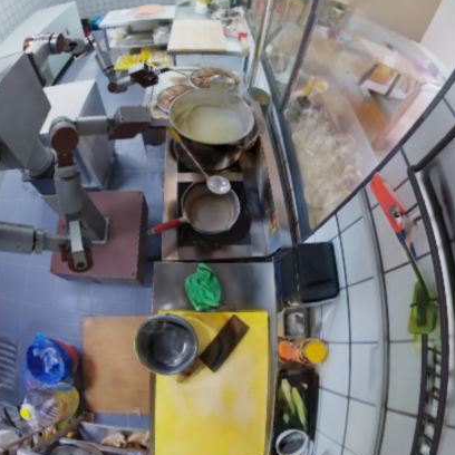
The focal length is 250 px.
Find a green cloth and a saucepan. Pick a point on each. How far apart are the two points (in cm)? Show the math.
Green cloth: at (206, 290), depth: about 88.5 cm
Saucepan: at (223, 207), depth: about 103.2 cm
Gap in the image plane: about 31.2 cm
Depth gap = 103.2 - 88.5 = 14.7 cm
Straight-line distance = sqrt(gap in the image plane^2 + depth gap^2) = sqrt(31.2^2 + 14.7^2) = 34.5 cm
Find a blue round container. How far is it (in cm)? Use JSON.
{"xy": [59, 359], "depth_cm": 130.2}
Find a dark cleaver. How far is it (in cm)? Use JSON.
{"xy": [221, 348], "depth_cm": 80.3}
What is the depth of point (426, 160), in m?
0.290
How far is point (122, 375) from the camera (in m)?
1.422
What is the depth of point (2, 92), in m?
0.493
